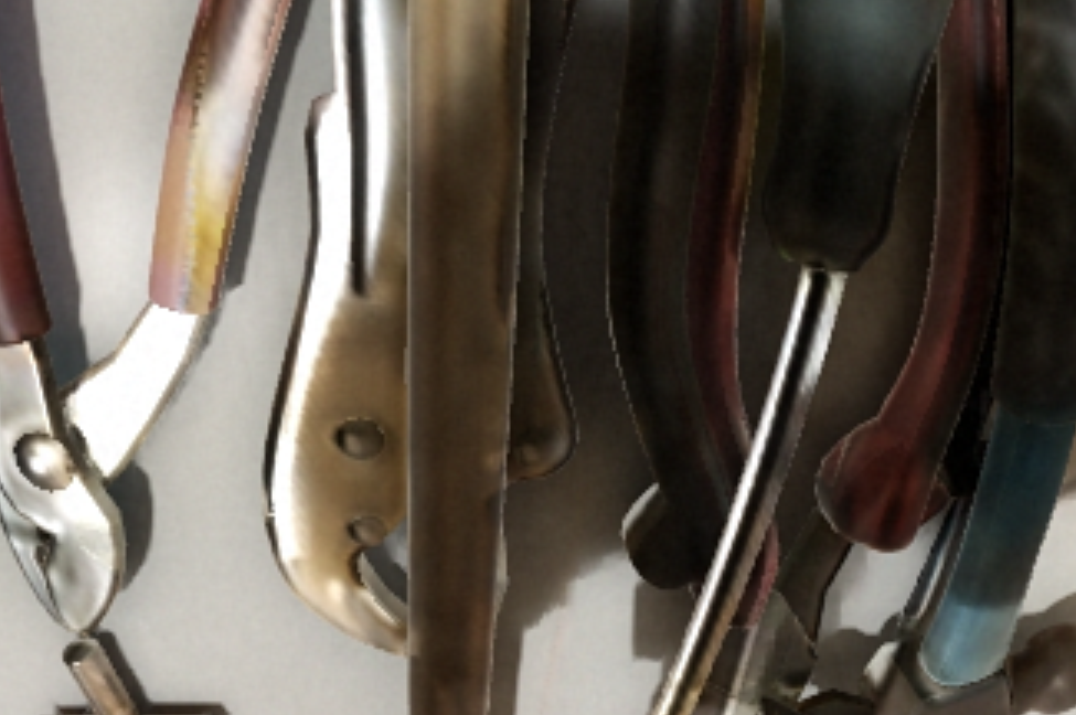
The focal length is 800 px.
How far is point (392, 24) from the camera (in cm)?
9.8
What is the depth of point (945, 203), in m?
0.11
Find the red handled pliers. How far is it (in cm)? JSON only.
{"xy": [81, 431], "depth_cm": 12.9}
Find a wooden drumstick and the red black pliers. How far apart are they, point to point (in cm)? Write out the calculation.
Wooden drumstick: pixel (461, 249), depth ≈ 9.9 cm
Red black pliers: pixel (683, 28), depth ≈ 9.5 cm
Offset in the image plane ≈ 4.2 cm
Depth offset = 9.9 − 9.5 = 0.4 cm
Distance = √(offset in the image plane² + depth offset²) = √(4.2² + 0.4²) = 4.2 cm
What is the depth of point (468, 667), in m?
0.13
